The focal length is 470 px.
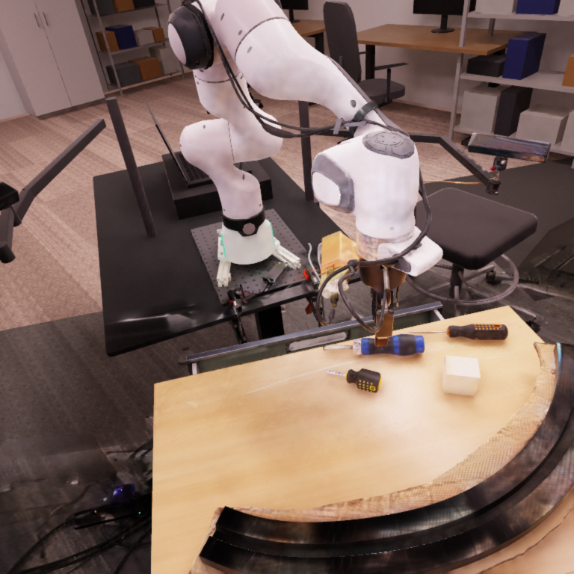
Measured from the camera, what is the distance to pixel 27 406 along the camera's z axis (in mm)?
2009

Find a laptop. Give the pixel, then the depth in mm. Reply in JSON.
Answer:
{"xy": [196, 179], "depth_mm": 1701}

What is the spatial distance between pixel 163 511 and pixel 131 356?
5.391 feet

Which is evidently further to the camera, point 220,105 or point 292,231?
point 292,231

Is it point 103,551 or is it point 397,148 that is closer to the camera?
point 397,148

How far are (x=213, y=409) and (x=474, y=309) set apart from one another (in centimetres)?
178.2

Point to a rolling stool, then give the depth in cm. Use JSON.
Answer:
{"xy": [463, 213], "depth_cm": 194.7}

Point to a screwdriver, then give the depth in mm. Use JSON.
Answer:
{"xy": [359, 378], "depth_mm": 784}

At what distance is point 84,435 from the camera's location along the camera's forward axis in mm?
1862

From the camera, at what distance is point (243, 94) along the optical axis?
805mm

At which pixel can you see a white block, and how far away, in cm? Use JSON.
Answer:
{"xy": [456, 370], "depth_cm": 75.7}

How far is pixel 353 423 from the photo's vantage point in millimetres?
747

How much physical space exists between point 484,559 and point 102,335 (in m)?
2.16

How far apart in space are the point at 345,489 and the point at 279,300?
647 millimetres

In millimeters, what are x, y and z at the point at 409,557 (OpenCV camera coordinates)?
(135, 300, 516)

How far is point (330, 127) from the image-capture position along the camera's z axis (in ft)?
2.56

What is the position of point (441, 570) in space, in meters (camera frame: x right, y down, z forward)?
(0.169, 0.311, 0.511)

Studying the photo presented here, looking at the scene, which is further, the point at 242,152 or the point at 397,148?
the point at 242,152

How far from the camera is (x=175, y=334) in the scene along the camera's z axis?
1.18m

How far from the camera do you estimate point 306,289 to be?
4.179 ft

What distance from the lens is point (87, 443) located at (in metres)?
1.83
